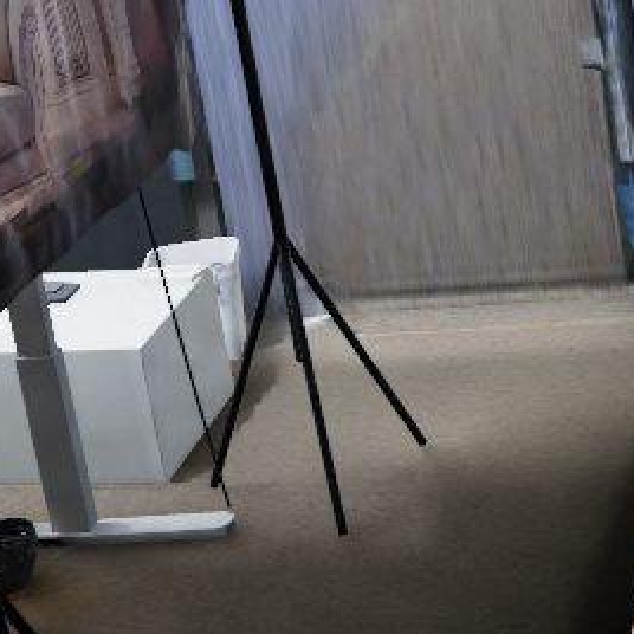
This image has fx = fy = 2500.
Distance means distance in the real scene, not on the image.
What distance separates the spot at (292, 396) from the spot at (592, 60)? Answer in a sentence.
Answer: Measured in 3D, the distance from the spot at (292, 396) to the spot at (592, 60) is 3.1 feet.
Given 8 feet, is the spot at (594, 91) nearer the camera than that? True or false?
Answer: false
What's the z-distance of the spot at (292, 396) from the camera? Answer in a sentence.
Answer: The scene depth at the spot at (292, 396) is 17.3 feet.
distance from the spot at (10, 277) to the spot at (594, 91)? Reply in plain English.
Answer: Straight-line distance, the spot at (10, 277) to the spot at (594, 91): 6.8 feet.
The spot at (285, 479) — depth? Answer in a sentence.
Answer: The camera's distance to the spot at (285, 479) comes out to 16.0 feet.
